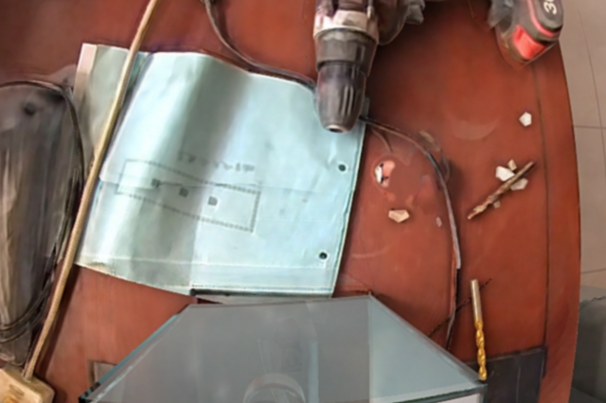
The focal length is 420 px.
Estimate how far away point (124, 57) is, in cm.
34.9
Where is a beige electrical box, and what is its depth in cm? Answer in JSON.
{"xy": [9, 392], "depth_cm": 28.3}
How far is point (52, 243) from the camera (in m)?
0.32
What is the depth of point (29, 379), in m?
0.30
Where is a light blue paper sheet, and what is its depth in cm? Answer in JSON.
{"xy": [174, 180], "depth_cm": 33.0}
